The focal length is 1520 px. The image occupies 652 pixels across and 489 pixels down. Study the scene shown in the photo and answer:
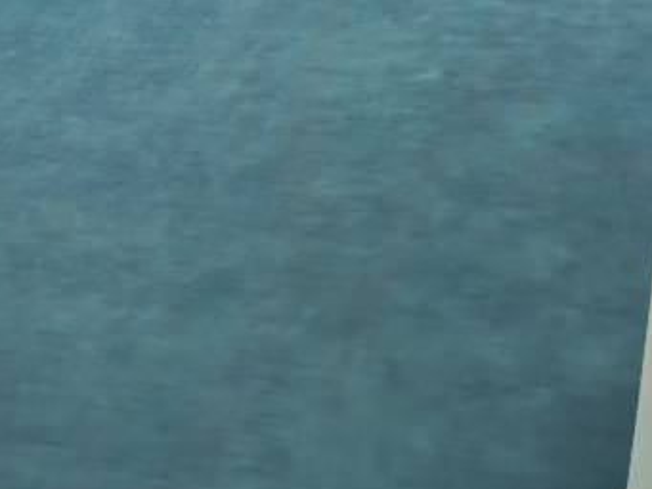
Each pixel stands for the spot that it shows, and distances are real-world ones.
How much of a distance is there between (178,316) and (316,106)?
0.103 meters

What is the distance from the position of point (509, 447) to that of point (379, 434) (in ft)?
0.087

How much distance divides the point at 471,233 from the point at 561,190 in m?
0.031

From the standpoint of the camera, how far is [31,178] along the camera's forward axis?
1.304 ft

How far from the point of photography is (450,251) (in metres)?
0.367

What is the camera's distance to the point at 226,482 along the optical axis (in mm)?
302

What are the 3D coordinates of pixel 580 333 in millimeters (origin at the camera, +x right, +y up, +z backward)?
(56, -20, -340)

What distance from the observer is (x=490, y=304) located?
349 millimetres

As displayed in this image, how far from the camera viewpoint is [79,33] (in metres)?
0.468

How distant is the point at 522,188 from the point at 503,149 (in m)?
0.019

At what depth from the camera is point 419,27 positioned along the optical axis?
18.43 inches

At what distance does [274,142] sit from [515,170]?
0.065 metres

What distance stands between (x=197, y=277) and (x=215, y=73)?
10.3 centimetres

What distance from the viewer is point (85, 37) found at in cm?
46.6

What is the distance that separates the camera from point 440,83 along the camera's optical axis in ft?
1.437

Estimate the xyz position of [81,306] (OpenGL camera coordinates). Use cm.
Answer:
(-5.6, -1.4, -35.1)

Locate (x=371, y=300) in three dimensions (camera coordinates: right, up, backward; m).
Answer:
(0.011, -0.013, -0.351)

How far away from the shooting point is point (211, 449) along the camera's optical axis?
1.015ft
